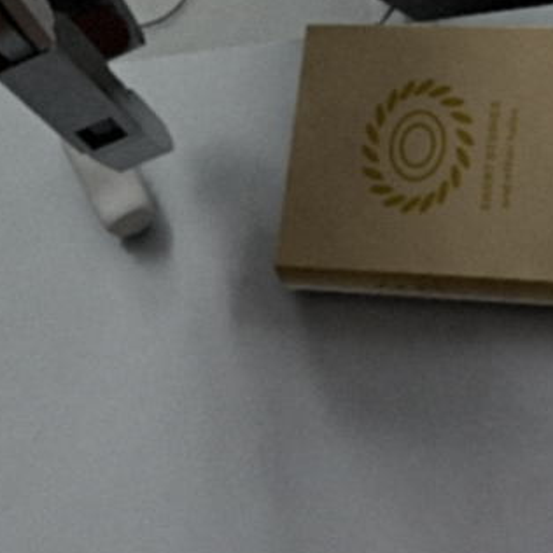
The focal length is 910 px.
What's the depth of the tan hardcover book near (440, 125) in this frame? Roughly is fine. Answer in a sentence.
I'd estimate 55 cm.
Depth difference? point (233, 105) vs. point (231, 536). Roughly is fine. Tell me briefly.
9 cm more distance.
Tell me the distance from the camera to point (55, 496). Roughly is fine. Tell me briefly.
About 59 cm.
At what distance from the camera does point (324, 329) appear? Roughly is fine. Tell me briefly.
Approximately 57 cm.
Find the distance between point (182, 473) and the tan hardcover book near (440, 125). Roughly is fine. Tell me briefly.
About 26 cm apart.
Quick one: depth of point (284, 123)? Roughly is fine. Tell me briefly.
63 cm from the camera.
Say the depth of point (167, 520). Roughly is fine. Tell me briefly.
Looks like 57 cm.
